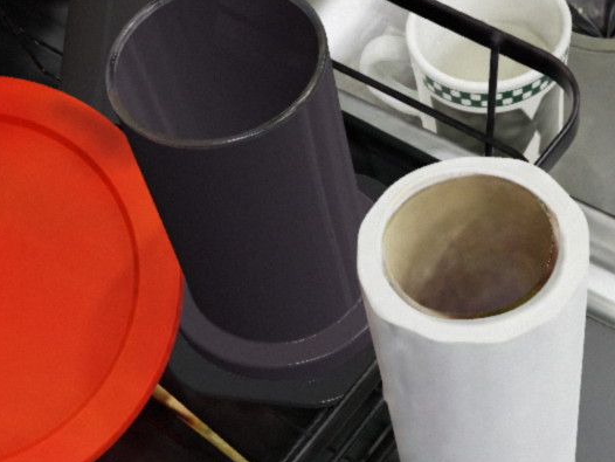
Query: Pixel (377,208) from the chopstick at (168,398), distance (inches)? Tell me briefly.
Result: Estimated: 7.7in.
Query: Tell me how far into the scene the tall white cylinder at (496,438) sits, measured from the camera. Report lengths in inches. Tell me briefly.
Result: I'd estimate 12.7in.
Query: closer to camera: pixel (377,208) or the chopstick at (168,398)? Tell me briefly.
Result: Going with pixel (377,208).
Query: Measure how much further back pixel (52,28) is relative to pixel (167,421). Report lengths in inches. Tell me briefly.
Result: Something like 4.8in.
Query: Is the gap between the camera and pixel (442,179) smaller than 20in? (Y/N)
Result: Y.
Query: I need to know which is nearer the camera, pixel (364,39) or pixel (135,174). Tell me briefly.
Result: That's pixel (135,174).
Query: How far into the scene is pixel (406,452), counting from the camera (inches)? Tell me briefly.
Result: I'd estimate 14.0in.
